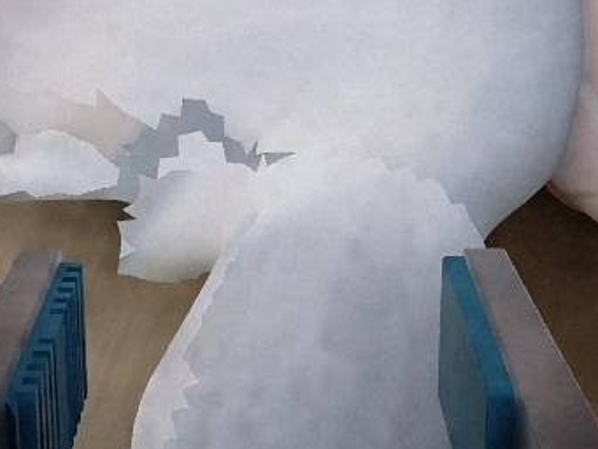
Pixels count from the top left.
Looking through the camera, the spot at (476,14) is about 13.8 inches away.
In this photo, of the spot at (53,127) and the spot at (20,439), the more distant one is the spot at (53,127).
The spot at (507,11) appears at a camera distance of 13.9 inches.
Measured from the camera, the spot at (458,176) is 14.1 inches away.
